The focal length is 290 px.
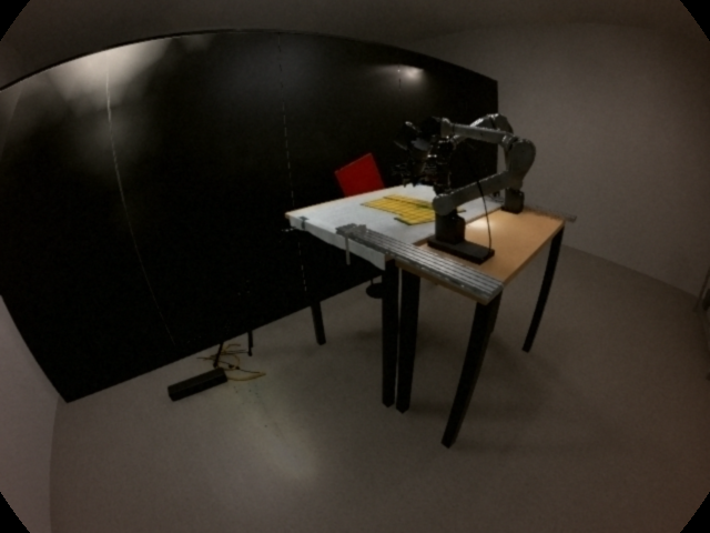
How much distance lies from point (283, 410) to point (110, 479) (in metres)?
0.95

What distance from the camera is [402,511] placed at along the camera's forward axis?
0.74m

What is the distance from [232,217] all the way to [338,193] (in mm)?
697

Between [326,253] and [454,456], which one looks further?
[326,253]

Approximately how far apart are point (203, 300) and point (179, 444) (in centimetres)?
80.0

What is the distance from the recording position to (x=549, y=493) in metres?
0.67

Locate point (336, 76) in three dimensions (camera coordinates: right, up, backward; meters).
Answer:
(-0.112, 1.162, -1.505)

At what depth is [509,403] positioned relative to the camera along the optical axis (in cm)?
110.5

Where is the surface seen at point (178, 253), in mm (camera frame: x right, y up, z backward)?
(-918, 66, -1310)

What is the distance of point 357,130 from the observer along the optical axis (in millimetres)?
1736

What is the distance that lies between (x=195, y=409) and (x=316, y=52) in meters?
2.05

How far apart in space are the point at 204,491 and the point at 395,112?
2.42m

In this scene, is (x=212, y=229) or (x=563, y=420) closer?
(x=563, y=420)

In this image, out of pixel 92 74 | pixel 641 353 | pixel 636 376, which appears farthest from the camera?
pixel 641 353

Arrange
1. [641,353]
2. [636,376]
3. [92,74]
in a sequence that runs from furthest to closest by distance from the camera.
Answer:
[641,353], [636,376], [92,74]

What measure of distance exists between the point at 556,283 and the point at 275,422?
7.398ft

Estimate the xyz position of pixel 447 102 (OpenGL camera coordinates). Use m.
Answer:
(0.806, 1.423, -2.155)

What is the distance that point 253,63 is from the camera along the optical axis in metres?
1.20

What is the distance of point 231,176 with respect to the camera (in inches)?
53.68

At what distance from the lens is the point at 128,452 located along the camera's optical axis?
0.86m

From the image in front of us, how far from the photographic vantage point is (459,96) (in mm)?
2224

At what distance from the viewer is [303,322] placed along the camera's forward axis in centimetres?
180.8
